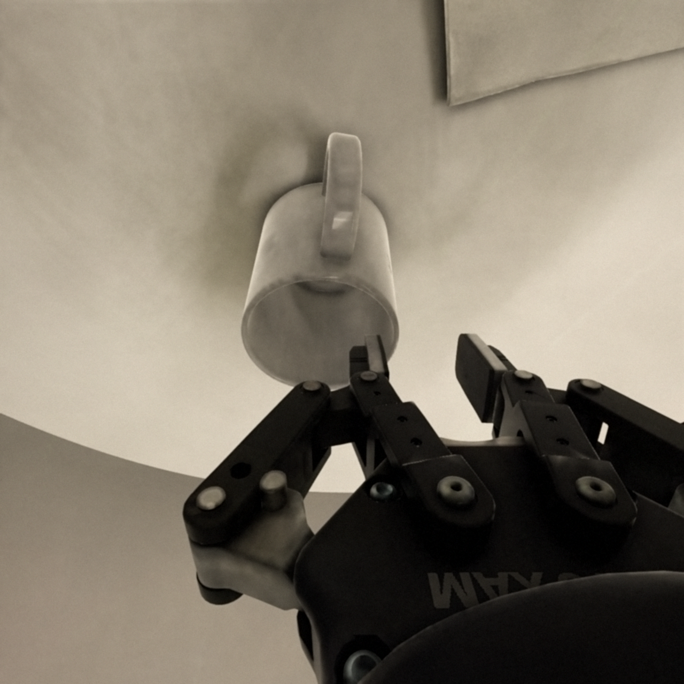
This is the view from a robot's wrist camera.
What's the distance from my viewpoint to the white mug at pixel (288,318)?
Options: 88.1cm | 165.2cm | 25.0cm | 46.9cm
25.0cm
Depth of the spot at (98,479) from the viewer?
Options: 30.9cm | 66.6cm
66.6cm
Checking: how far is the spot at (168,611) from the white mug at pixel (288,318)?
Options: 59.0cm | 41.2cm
59.0cm
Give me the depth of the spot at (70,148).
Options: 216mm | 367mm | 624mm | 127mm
216mm
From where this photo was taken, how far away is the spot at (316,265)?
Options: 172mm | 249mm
172mm
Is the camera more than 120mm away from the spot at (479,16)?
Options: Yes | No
Yes
